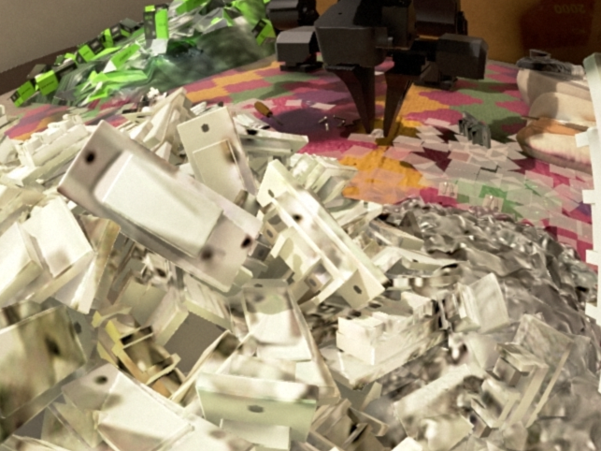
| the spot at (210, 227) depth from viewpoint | 9.6 cm. |
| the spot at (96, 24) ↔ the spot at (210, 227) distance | 197.7 cm. |
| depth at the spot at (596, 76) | 3.9 cm. |
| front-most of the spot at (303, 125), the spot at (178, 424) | The spot at (178, 424). |
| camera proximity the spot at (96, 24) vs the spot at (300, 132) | The spot at (300, 132). |
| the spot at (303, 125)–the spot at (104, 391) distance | 37.4 cm. |
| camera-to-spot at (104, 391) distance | 6.9 cm. |
